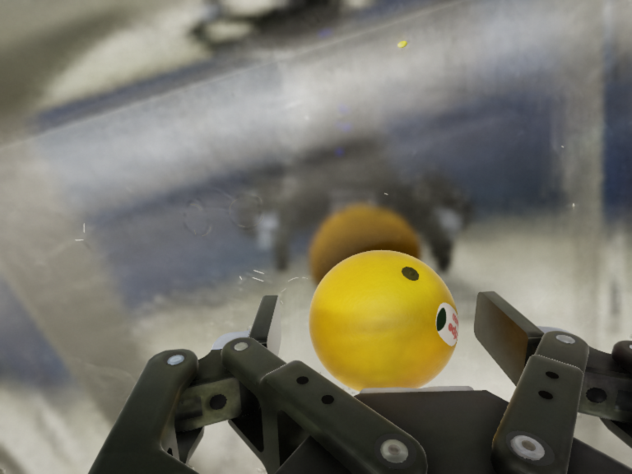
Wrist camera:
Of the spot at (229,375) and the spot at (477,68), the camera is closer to the spot at (229,375).
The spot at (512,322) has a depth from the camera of 13 cm.
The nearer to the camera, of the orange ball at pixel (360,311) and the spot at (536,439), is the spot at (536,439).
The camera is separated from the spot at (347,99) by 15 cm.
